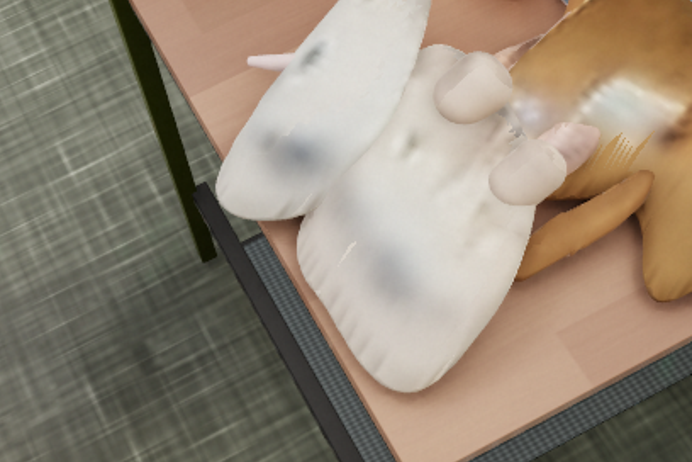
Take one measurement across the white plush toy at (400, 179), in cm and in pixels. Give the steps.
Real size ≈ 20.2 cm
Edge pixels: (291, 54), (503, 297)
Size in pixels = √((503 − 291)² + (297 − 54)²) = 322 px
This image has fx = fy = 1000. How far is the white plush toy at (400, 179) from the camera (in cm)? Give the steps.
Depth = focal length × real size ÷ size in pixels = 1000 × 20.2 ÷ 322 = 62.7 cm
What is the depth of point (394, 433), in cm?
57.5
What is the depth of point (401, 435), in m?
0.574
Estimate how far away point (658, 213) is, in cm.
59.1
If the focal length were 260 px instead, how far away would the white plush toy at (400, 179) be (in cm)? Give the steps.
Depth = focal length × real size ÷ size in pixels = 260 × 20.2 ÷ 322 = 16.3 cm
